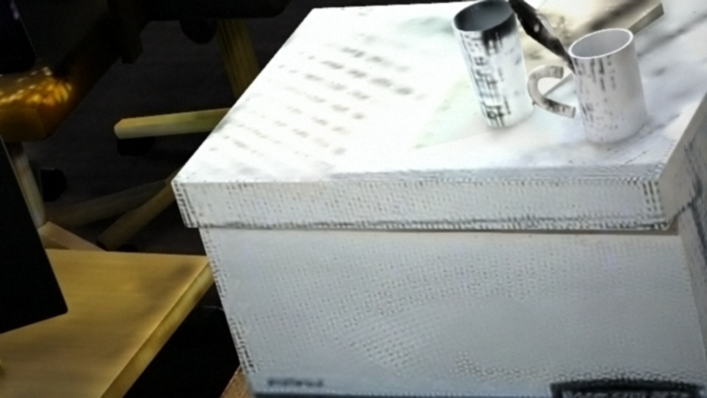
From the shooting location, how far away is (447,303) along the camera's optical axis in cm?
237.0

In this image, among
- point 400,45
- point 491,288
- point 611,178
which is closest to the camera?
point 611,178

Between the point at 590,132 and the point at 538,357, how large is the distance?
23.2 cm

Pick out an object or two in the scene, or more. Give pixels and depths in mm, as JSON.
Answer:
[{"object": "white mug", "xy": [606, 77], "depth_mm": 2216}, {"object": "white cup", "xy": [491, 82], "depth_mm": 2303}, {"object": "black utensil", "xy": [537, 21], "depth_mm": 2218}]

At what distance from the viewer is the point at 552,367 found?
236.1 centimetres

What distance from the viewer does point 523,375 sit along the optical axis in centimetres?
238.0

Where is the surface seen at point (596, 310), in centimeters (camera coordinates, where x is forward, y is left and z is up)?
(230.7, -21.4, -9.8)

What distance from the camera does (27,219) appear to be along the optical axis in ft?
8.171

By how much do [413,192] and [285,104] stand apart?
0.239 meters

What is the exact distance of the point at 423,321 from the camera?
7.851ft

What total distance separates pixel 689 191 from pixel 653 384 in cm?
19.2

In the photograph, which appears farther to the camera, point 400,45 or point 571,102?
point 400,45

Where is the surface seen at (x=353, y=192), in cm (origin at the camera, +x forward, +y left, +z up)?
(232.3, 0.0, 0.6)

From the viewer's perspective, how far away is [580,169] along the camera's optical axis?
2225mm

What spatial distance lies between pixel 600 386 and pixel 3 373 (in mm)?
641

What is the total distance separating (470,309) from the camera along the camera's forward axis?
7.752ft

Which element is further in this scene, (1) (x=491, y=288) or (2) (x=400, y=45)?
(2) (x=400, y=45)

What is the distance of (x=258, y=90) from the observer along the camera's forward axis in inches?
99.44
